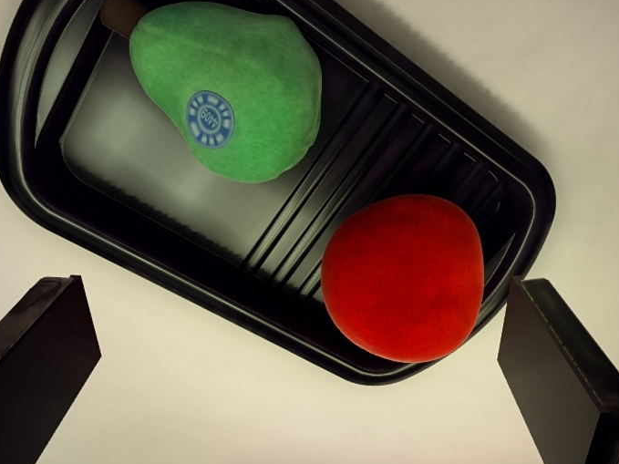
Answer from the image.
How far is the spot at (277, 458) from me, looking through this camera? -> 34.6 centimetres.
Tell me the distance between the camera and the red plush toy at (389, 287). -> 20.8 centimetres.
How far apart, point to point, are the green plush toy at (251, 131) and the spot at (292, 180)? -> 7.6 centimetres.
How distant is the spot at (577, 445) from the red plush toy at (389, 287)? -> 13.5 centimetres.
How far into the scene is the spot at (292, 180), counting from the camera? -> 26.2 centimetres.
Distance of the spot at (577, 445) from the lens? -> 7.3 centimetres.
